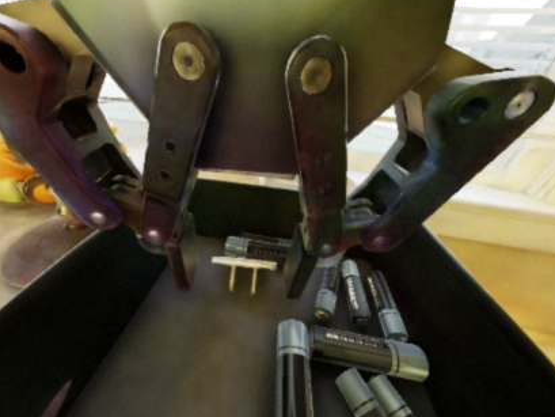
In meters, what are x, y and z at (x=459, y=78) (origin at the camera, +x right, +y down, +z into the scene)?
(0.043, -0.031, 0.059)

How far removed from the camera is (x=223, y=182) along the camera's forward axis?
0.15 m

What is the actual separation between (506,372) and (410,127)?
0.09 metres

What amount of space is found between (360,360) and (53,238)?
19.7cm

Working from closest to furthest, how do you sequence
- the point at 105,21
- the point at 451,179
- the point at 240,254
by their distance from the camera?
the point at 105,21 < the point at 451,179 < the point at 240,254

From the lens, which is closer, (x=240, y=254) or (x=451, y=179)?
(x=451, y=179)

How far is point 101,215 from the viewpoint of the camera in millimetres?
66

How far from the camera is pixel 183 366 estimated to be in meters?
0.08

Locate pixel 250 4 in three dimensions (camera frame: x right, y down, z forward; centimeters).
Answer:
(-0.6, -3.8, 4.3)

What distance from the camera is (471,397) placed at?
0.256 feet

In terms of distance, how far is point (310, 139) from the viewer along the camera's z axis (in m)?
0.05

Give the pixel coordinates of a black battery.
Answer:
(293,406)

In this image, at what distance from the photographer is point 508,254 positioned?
538 mm

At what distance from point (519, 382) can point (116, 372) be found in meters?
0.15

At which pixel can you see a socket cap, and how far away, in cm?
[251, 262], 10.8 cm

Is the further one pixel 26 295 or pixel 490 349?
pixel 490 349

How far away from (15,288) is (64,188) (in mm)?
116

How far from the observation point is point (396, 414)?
7.6 cm

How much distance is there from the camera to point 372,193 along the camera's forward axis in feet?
0.31
